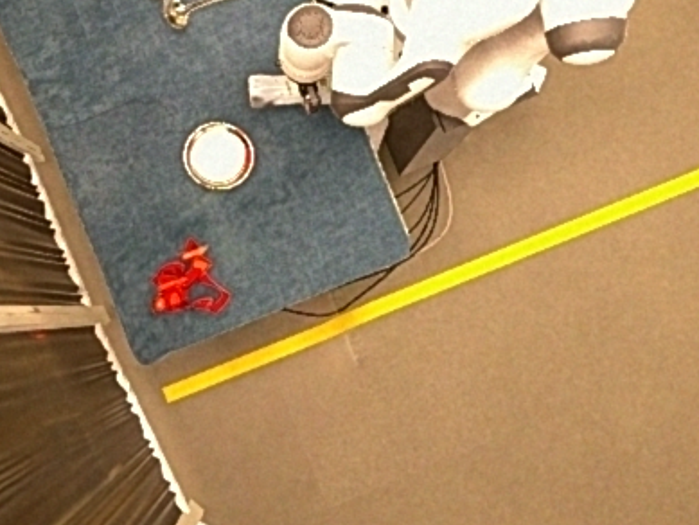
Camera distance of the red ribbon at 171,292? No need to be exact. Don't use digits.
One hundred seventy-four centimetres
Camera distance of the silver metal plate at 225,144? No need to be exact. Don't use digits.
One hundred eighty centimetres
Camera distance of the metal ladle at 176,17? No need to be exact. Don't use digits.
One hundred eighty centimetres
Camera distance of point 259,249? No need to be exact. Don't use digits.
One hundred seventy-nine centimetres
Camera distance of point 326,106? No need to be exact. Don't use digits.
One hundred eighty-one centimetres
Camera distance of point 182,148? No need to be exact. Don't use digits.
One hundred eighty centimetres
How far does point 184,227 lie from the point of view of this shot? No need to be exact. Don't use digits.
One hundred seventy-nine centimetres
